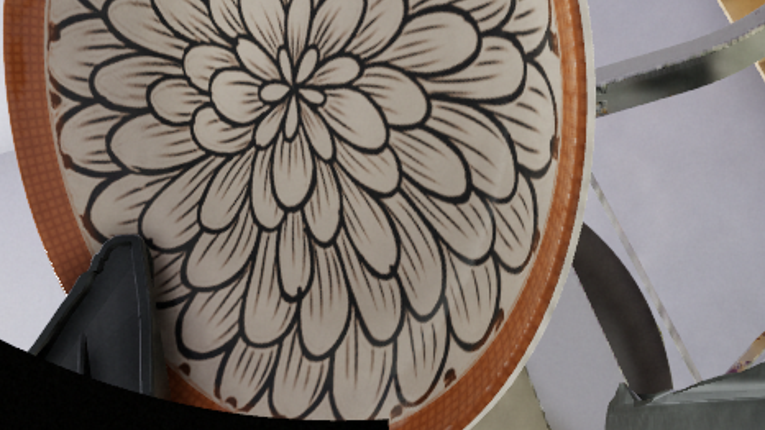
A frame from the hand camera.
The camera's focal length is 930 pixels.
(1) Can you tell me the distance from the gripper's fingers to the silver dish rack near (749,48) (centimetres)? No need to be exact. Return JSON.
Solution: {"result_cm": 32}
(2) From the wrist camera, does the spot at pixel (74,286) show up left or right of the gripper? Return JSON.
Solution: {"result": "left"}
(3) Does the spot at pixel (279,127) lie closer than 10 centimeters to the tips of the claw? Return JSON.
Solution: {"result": false}
